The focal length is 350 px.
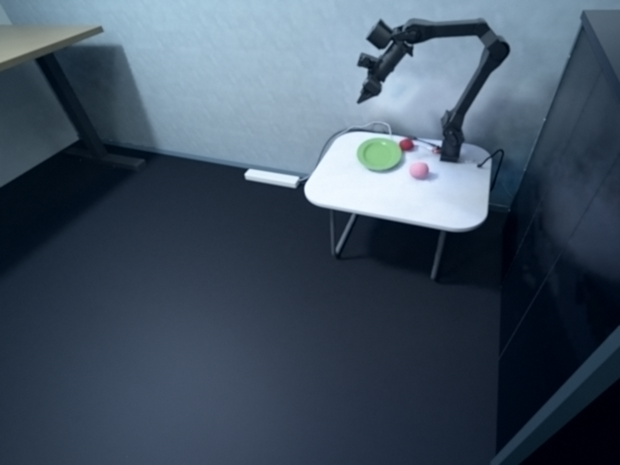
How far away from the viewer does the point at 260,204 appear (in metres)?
1.741

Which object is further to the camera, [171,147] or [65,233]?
[171,147]

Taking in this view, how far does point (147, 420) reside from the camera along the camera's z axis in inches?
40.90

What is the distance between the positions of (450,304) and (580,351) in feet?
2.242

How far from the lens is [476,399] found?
1002 mm

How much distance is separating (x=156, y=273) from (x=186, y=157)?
0.924 meters

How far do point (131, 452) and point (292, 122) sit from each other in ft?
4.575

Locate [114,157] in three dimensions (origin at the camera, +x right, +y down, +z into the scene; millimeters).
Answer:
(-1191, -456, 2148)

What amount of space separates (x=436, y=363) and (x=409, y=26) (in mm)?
1002

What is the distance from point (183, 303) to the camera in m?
1.339

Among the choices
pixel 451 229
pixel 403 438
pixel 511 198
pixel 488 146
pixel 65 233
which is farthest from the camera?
pixel 65 233

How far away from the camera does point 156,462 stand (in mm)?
957

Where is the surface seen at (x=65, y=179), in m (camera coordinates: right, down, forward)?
(-1.442, -0.313, 2.080)

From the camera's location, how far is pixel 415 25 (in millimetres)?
1005

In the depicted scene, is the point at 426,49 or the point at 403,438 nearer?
the point at 403,438

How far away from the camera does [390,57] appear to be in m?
1.078

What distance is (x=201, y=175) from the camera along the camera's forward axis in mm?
1980
